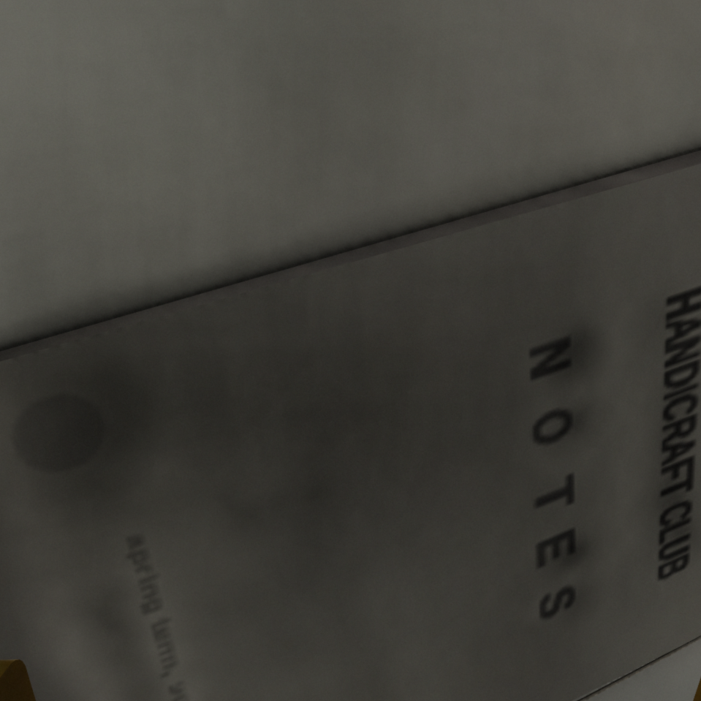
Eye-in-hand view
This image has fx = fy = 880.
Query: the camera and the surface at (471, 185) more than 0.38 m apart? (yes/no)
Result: no
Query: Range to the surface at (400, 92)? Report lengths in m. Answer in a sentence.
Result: The surface at (400, 92) has a depth from the camera of 0.196 m.
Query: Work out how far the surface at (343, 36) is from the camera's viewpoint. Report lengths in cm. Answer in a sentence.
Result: From where the picture was taken, the surface at (343, 36) is about 18.6 cm away.
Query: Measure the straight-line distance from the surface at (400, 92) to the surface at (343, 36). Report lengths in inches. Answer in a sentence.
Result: Between the surface at (400, 92) and the surface at (343, 36), the distance is 0.7 in.
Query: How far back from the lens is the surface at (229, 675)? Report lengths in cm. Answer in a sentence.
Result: Relative to the camera, the surface at (229, 675) sits at a depth of 22.4 cm.
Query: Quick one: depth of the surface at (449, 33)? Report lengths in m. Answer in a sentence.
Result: Measured from the camera, the surface at (449, 33) is 0.196 m away.
